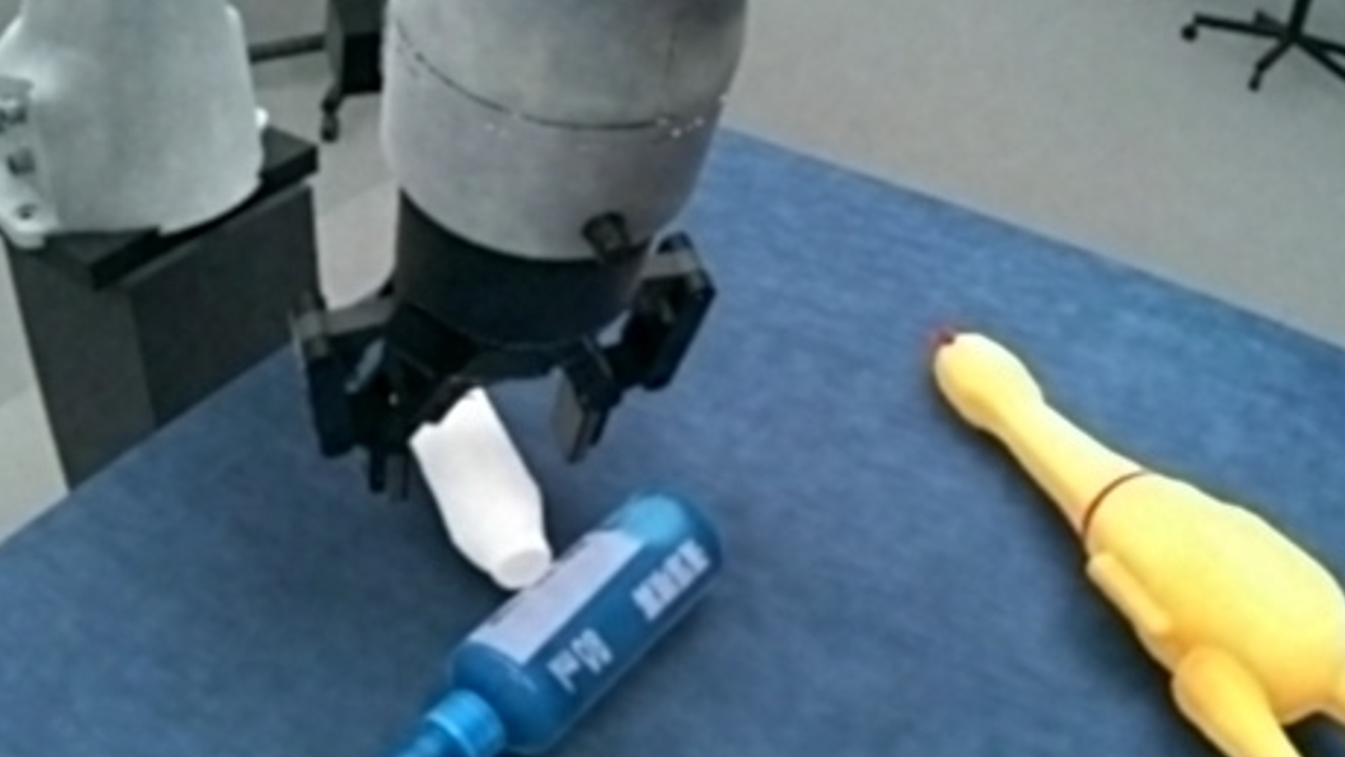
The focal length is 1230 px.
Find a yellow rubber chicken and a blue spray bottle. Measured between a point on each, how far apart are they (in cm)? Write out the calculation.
Yellow rubber chicken: pixel (1229, 568), depth: about 41.7 cm
Blue spray bottle: pixel (580, 659), depth: about 38.4 cm
Offset across the image: about 22.7 cm
Depth offset = 41.7 - 38.4 = 3.3 cm
Distance = sqrt(offset across the image^2 + depth offset^2) = sqrt(22.7^2 + 3.3^2) = 22.9 cm
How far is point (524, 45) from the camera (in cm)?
25.4
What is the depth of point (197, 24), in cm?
58.0
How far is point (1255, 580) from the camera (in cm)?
41.1
